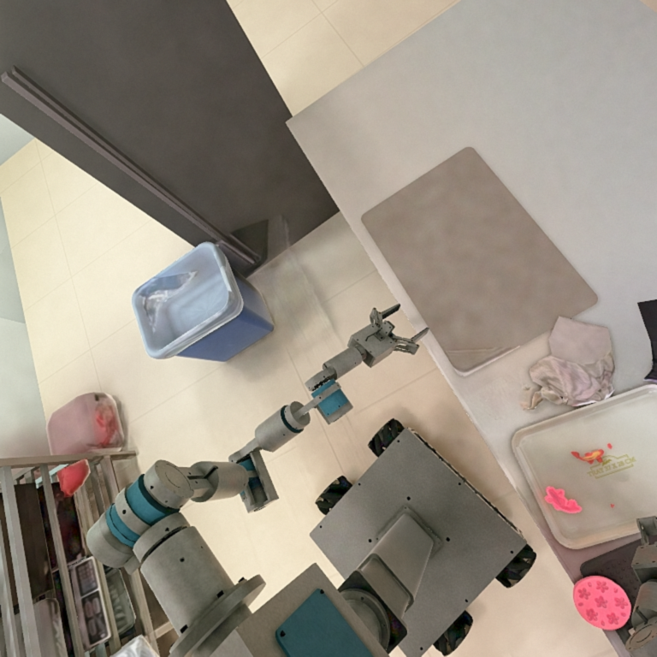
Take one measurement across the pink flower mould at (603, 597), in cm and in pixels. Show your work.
Real span: about 10.3 cm
Edges: (588, 621), (614, 582)
Span in pixels = sqrt((614 - 588)^2 + (621 - 582)^2) = 47 px
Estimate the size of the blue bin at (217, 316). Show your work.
Real span: about 58.6 cm
Edges: (145, 349), (247, 280)
Span in pixels = sqrt((247 - 145)^2 + (349 - 280)^2) = 123 px
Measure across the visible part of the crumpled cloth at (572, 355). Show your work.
Real span: about 20.6 cm
Edges: (571, 399), (574, 320)
Span in pixels = sqrt((574 - 571)^2 + (399 - 320)^2) = 79 px
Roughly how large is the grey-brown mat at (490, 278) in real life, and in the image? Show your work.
Real span: about 59.7 cm
Edges: (424, 173), (530, 340)
Span in pixels = sqrt((530 - 424)^2 + (340 - 173)^2) = 198 px
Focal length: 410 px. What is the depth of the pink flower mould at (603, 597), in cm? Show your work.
Depth = focal length * real span / span in pixels = 410 * 10.3 / 47 = 89.9 cm
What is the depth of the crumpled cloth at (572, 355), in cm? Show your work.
Depth = focal length * real span / span in pixels = 410 * 20.6 / 79 = 106.9 cm
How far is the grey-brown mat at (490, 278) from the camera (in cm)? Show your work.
Depth = focal length * real span / span in pixels = 410 * 59.7 / 198 = 123.6 cm
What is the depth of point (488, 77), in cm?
129.3
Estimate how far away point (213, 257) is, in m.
1.92
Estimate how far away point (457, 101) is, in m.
1.31
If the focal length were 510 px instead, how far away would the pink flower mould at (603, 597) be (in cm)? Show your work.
Depth = focal length * real span / span in pixels = 510 * 10.3 / 47 = 111.8 cm
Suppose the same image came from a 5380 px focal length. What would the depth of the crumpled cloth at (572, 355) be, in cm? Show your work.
Depth = focal length * real span / span in pixels = 5380 * 20.6 / 79 = 1402.9 cm
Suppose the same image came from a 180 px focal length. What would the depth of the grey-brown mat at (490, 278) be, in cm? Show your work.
Depth = focal length * real span / span in pixels = 180 * 59.7 / 198 = 54.3 cm
